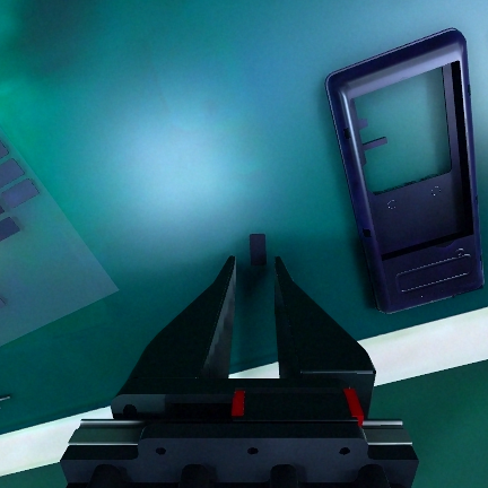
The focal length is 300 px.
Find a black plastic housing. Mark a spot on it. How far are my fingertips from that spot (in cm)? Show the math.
Where the fingertips would meet: pixel (255, 280), depth ~ 15.9 cm
Black plastic housing: pixel (426, 254), depth ~ 14.9 cm
Forward = object depth - fingertip depth = 14.9 - 15.9 = -1.0 cm
Right of the fingertips ~ 8.4 cm
Down from the fingertips ~ -1.3 cm
Total distance = sqrt(forward**2 + right**2 + down**2) = sqrt((-1.0)**2 + 8.4**2 + (-1.3)**2) = 8.6 cm
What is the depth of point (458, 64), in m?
0.120
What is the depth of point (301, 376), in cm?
8.2
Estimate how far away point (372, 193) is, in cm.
14.5
